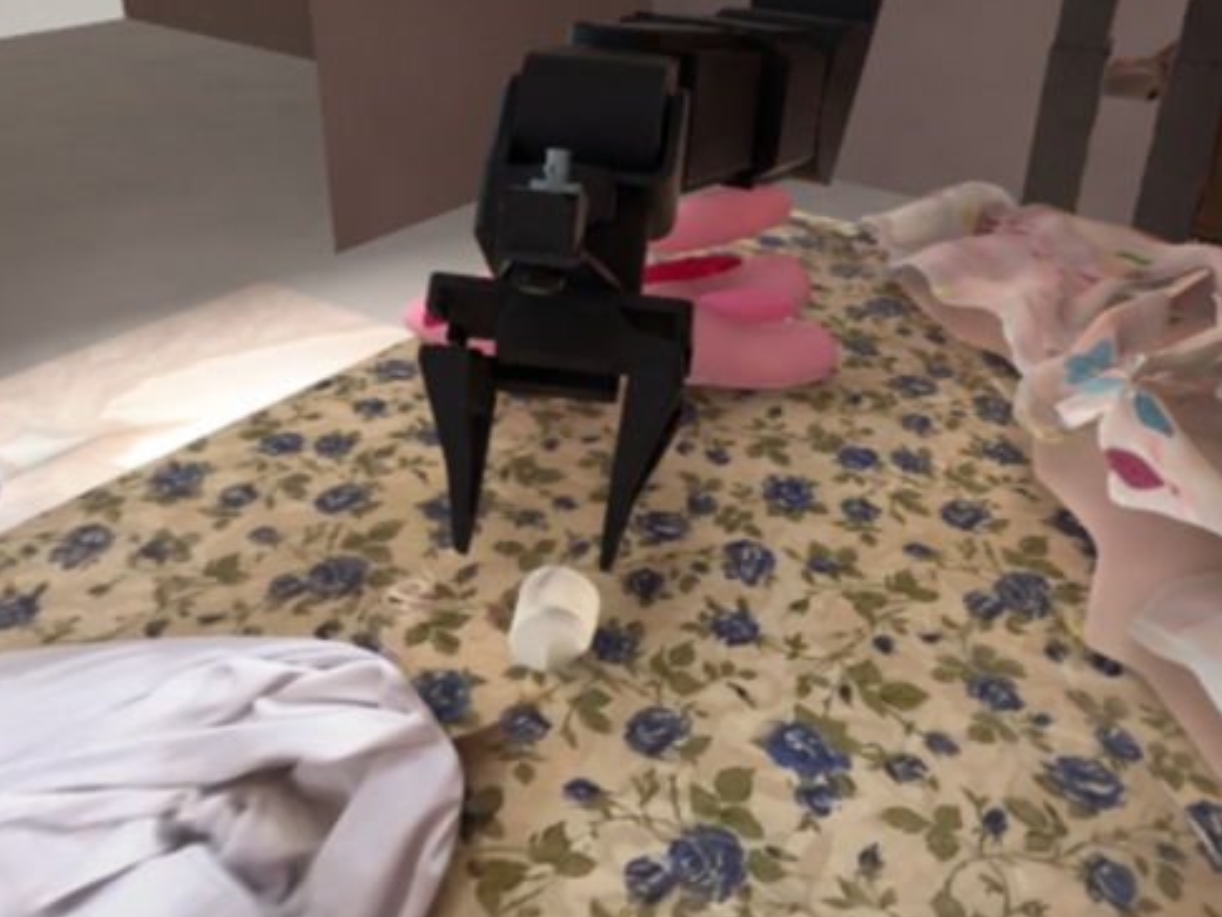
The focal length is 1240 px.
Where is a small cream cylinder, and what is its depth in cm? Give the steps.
Position in the image: (550, 641)
Edges: (541, 672), (569, 567)
Apparent span = √((569 − 541)² + (672 − 567)²) = 109 px
Physical span ≈ 4.2 cm
Depth = focal length × physical span / apparent span = 1240 × 4.2 / 109 = 47.8 cm
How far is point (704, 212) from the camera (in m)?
0.70
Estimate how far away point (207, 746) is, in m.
0.41
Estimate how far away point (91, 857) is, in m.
0.36
